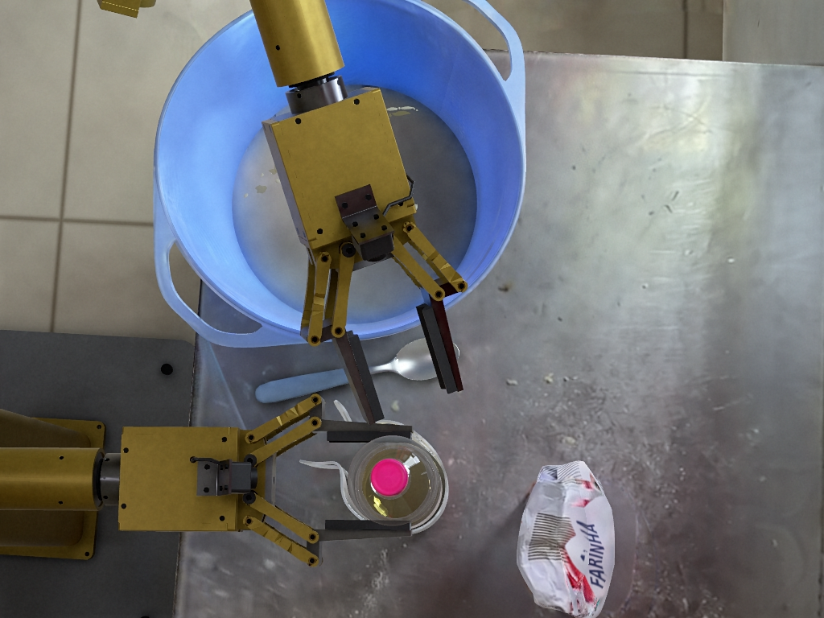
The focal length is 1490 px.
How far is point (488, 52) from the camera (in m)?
1.447
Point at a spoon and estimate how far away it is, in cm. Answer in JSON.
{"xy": [307, 385], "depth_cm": 139.2}
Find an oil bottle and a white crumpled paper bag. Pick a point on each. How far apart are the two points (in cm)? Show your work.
Oil bottle: pixel (401, 477), depth ≈ 112.7 cm
White crumpled paper bag: pixel (558, 549), depth ≈ 124.8 cm
Gap in the image plane ≈ 15.0 cm
Depth gap = 124.8 - 112.7 = 12.1 cm
Total distance = √(gap in the image plane² + depth gap²) = √(15.0² + 12.1²) = 19.3 cm
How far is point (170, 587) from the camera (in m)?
2.094
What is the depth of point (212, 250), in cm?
131.7
